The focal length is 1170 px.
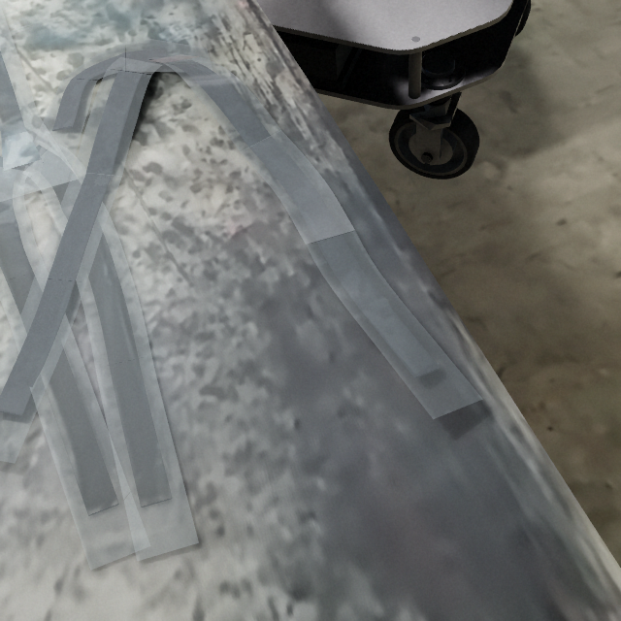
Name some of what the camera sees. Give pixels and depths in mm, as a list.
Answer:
- long grey strap (383, 318): 1035 mm
- grey forked strap (111, 478): 963 mm

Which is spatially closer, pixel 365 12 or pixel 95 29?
pixel 95 29

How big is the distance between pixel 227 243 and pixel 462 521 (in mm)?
353

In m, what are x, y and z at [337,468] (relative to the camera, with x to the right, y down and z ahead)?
(0.022, 0.129, 0.961)

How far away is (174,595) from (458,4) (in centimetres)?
123.6

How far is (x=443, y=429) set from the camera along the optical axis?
976 mm

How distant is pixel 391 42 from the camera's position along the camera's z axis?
1819 millimetres

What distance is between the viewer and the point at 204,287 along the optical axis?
1078 mm

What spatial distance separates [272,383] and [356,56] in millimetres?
1071

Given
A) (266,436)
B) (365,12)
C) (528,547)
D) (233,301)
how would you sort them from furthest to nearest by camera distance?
(365,12)
(233,301)
(266,436)
(528,547)

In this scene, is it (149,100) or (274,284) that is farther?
(149,100)

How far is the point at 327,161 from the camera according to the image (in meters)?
1.158

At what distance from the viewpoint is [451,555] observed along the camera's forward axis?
0.911 metres

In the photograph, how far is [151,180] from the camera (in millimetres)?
1158

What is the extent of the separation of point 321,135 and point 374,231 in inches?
5.33

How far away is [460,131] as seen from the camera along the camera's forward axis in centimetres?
201.4

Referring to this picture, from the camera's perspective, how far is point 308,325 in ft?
3.432

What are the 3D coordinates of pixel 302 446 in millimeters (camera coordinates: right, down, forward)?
(-7, 113, 975)
